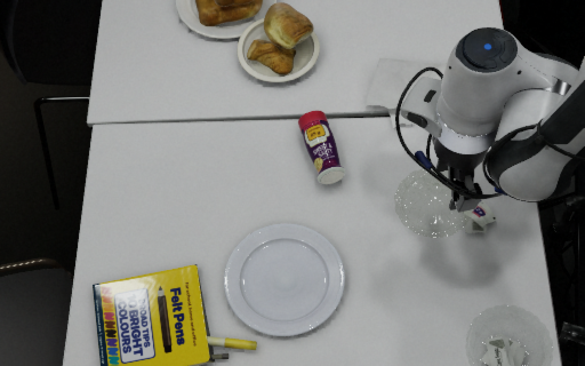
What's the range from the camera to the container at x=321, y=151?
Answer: 4.8 ft.
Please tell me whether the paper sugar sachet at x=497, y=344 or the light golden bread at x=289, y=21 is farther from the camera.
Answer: The light golden bread.
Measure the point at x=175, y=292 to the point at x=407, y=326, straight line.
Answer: 1.2 ft.
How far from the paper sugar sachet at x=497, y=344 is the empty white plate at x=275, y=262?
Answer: 1.2 ft.
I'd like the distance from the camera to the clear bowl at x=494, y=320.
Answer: 4.4 ft.
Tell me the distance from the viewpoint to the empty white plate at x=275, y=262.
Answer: 4.7 ft.
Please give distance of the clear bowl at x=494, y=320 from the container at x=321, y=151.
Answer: 1.3 ft.
